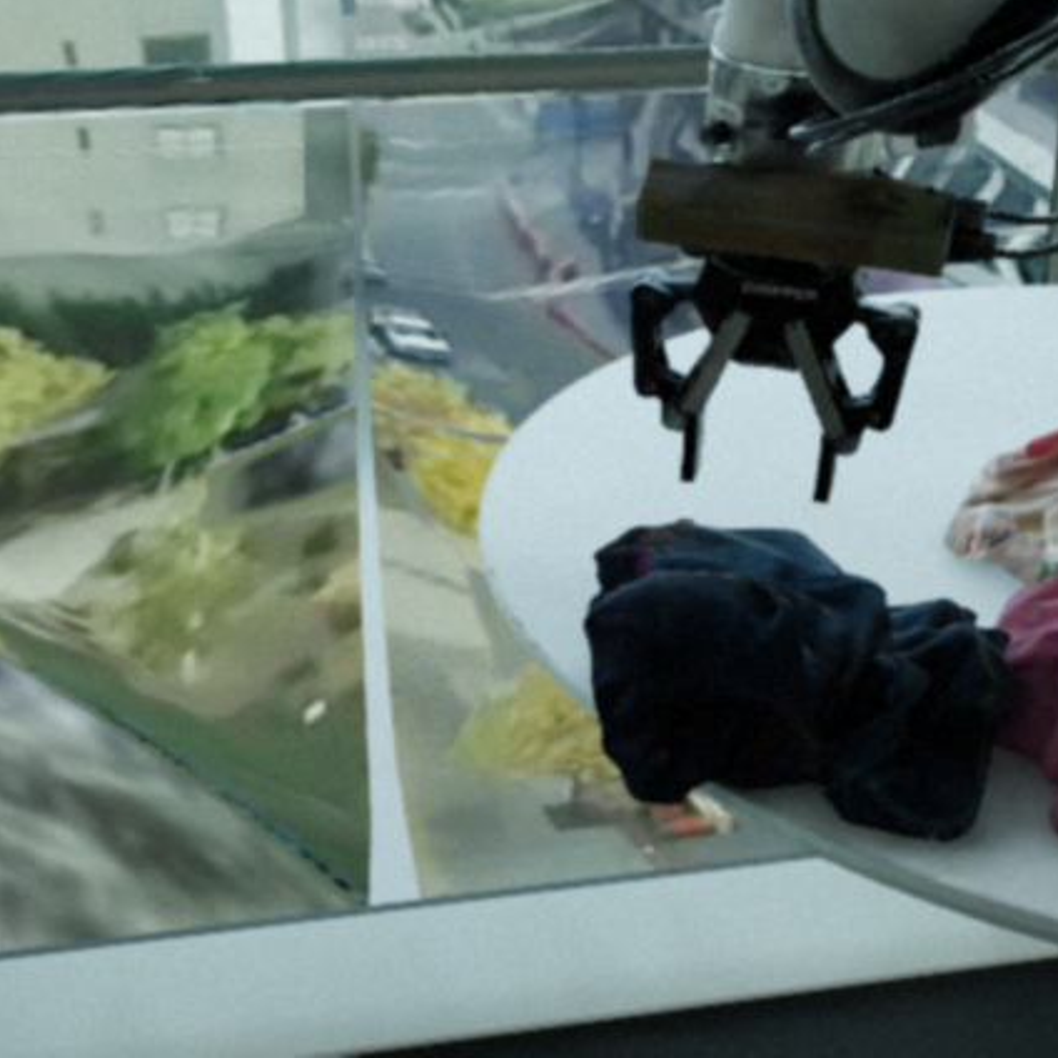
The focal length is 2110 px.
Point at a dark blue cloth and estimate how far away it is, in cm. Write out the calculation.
Location: (782, 622)
Edge pixels: (589, 649), (1010, 705)
Apparent size = √((1010 - 589)² + (705 - 649)²) = 425 px
Physical size ≈ 21.0 cm
Depth = focal length × physical size / apparent size = 2110 × 21.0 / 425 = 104.3 cm
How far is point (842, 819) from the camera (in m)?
0.999
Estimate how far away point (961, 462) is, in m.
1.420
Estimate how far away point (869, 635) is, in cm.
106.7
